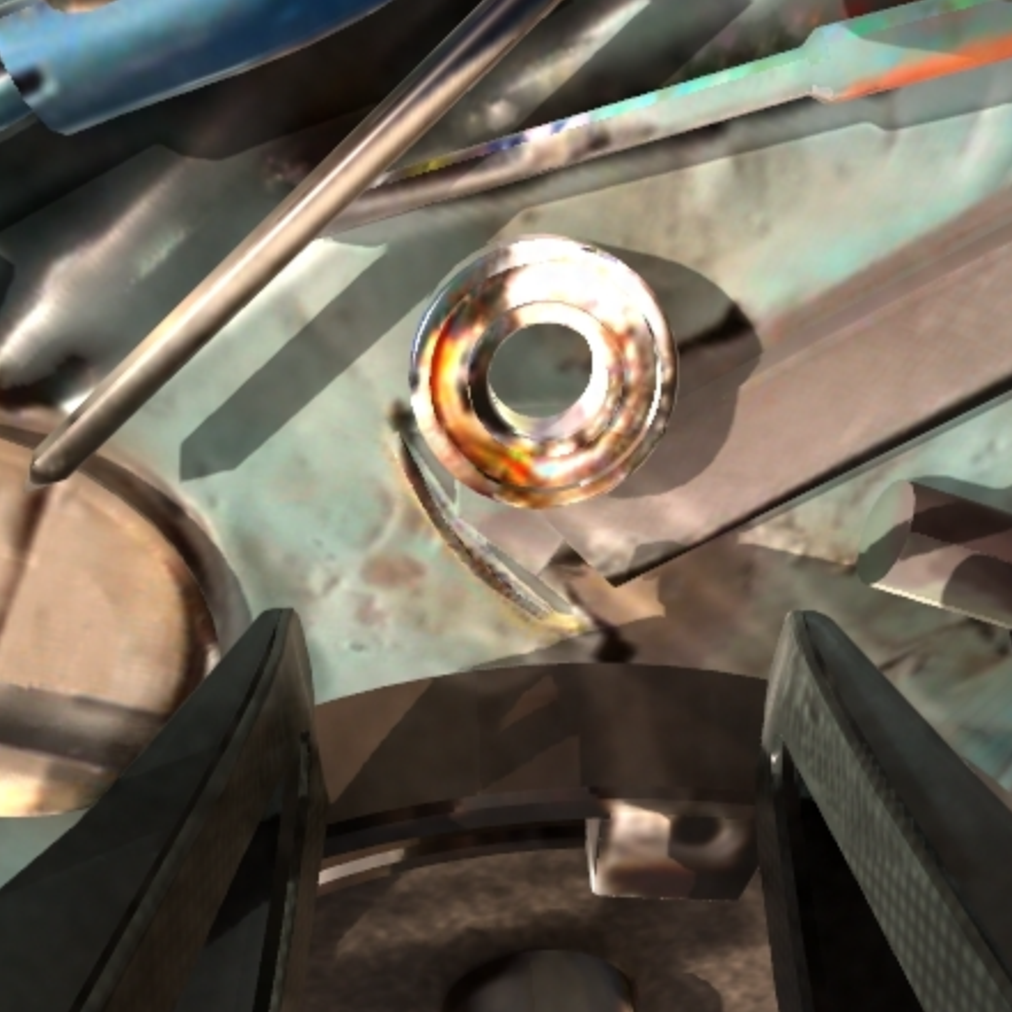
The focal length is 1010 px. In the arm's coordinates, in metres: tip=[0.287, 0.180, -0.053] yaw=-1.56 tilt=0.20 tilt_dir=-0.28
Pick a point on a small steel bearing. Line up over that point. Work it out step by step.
Small steel bearing: at (581, 455)
Spot straight below the gripper: (516, 505)
Offset right in the picture ≈ 0.008 m
Offset up in the picture ≈ 0.006 m
Picture right, in the arm's axes = (cos(yaw), sin(yaw)) = (cos(-1.56), sin(-1.56)) = (0.011, -1.000)
Picture up, in the arm's axes = (-sin(yaw), cos(yaw)) = (1.000, 0.011)
Move = offset right * picture right + offset up * picture up = 0.008 * (0.011, -1.000) + 0.006 * (1.000, 0.011) = (0.006, -0.008) m
New position = tip + move = (0.287, 0.180) + (0.006, -0.008) = (0.293, 0.172) m
Distance to move = sqrt(0.006^2 + (-0.008)^2) = 0.010 m
Already lined up (within 0.02 m)? 0.010 < 0.02, so yes
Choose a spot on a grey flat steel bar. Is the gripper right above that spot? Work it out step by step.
Grey flat steel bar: at (976, 329)
Spot straight below the gripper: (516, 505)
Offset right in the picture ≈ 0.061 m
Offset up in the picture ≈ 0.018 m
Picture right, in the arm's axes = (cos(yaw), sin(yaw)) = (cos(-1.56), sin(-1.56)) = (0.011, -1.000)
Picture up, in the arm's axes = (-sin(yaw), cos(yaw)) = (1.000, 0.011)
Move = offset right * picture right + offset up * picture up = 0.061 * (0.011, -1.000) + 0.018 * (1.000, 0.011) = (0.019, -0.061) m
New position = tip + move = (0.287, 0.180) + (0.019, -0.061) = (0.306, 0.119) m
Distance to move = sqrt(0.019^2 + (-0.061)^2) = 0.064 m
Lined up (within 0.02 m)? 0.064 >= 0.02, so no
